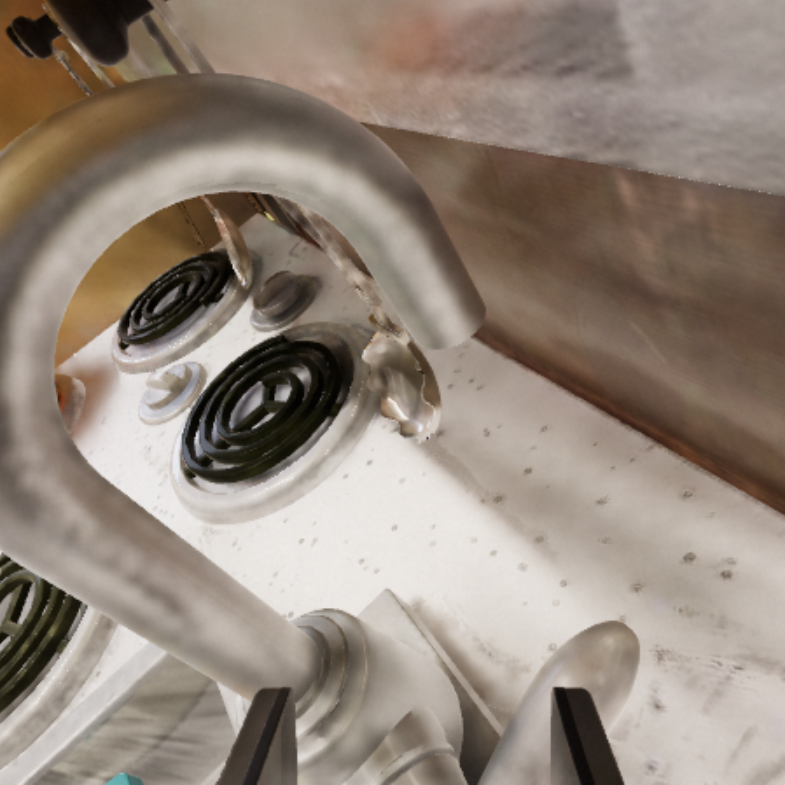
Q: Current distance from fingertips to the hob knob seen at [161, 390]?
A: The hob knob seen at [161, 390] is 34.7 cm away.
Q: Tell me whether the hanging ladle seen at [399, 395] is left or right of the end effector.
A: Confirmed: left.
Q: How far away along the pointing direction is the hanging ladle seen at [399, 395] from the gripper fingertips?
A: About 10.5 cm.
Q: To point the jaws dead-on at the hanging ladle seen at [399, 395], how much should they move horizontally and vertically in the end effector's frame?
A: The in-plane displacement from the gripper axis to the hanging ladle seen at [399, 395] amounts to 1.0 cm left and 4.2 cm up.
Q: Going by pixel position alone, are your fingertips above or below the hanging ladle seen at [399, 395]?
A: In the photo, the fingertips are below the hanging ladle seen at [399, 395].
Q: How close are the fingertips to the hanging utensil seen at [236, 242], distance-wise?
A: Estimated at 26.6 cm.
